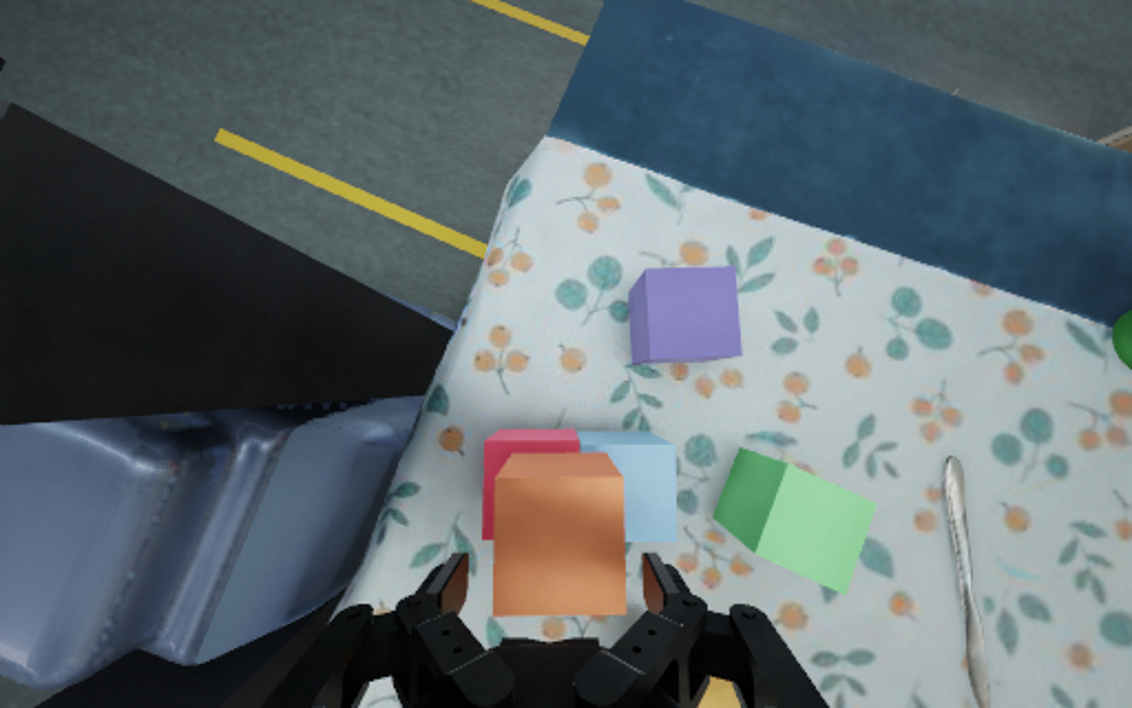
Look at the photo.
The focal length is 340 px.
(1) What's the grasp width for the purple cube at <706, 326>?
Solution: 8.6 cm
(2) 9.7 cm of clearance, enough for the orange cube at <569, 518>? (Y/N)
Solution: Y
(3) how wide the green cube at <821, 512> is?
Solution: 7.0 cm
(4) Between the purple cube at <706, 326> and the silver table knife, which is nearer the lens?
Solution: The purple cube
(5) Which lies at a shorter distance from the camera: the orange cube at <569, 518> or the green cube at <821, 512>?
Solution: The orange cube
